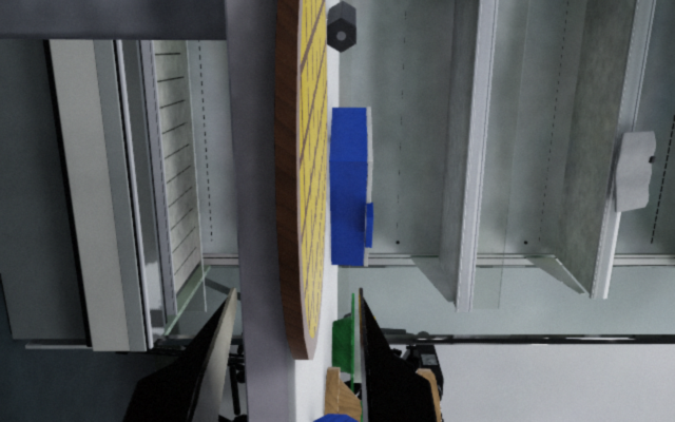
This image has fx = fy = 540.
lateral move to align with the box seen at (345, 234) - Right 17 millimeters.
point (263, 212) left-right relation to gripper - Left.
point (276, 127) left/right from fingers - Left 4 millimeters.
